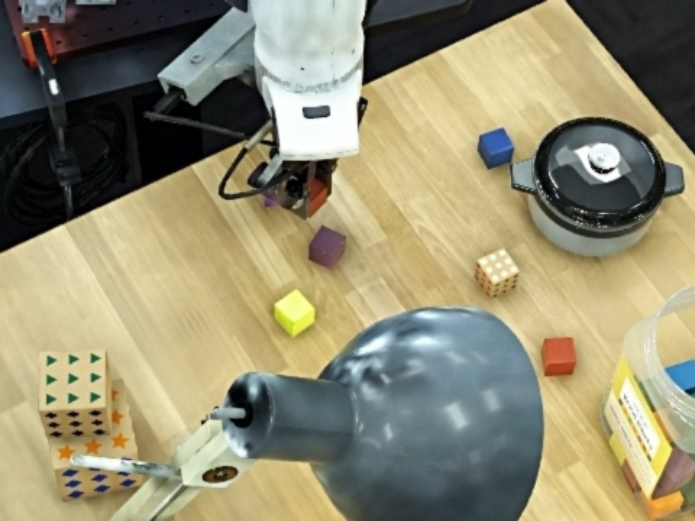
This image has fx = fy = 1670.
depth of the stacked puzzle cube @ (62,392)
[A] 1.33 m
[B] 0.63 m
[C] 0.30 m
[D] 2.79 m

[A] 1.33 m

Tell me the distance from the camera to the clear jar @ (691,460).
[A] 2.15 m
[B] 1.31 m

[B] 1.31 m

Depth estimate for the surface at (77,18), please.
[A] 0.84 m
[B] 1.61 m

[B] 1.61 m

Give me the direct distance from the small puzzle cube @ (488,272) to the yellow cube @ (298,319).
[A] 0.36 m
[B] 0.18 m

[B] 0.18 m

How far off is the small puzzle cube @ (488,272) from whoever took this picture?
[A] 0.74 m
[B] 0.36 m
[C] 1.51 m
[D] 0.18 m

[C] 1.51 m

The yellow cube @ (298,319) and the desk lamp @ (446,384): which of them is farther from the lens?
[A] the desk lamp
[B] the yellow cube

[B] the yellow cube

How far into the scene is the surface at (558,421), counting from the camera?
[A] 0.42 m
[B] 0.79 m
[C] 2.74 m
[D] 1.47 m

[D] 1.47 m

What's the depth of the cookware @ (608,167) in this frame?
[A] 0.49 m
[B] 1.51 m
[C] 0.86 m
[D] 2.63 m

[B] 1.51 m

